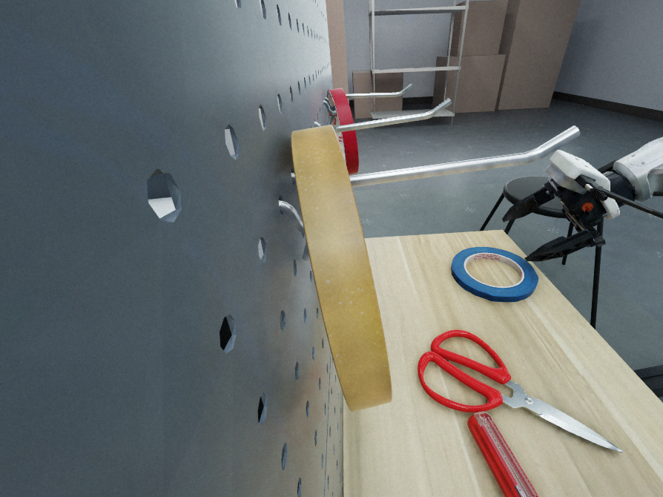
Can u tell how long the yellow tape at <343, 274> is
At full length, the yellow tape at <343, 274> measures close to 8.3 centimetres.

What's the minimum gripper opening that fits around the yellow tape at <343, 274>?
The true width of the yellow tape at <343, 274> is 1.3 centimetres.

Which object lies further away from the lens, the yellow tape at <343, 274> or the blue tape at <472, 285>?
As for the yellow tape at <343, 274> and the blue tape at <472, 285>, the farther away is the blue tape.

